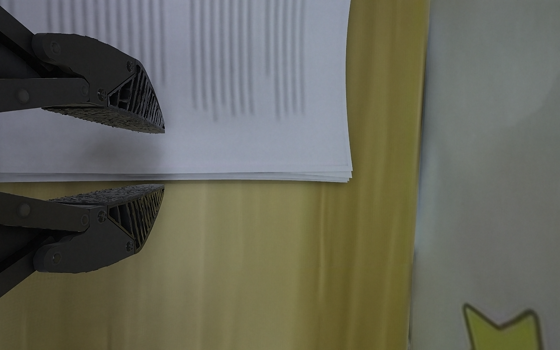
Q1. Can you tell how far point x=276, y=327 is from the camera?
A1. 26.2 centimetres

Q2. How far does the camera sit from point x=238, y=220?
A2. 24.9 centimetres

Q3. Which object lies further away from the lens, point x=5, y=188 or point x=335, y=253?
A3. Point x=335, y=253

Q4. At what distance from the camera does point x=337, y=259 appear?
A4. 27.4 centimetres

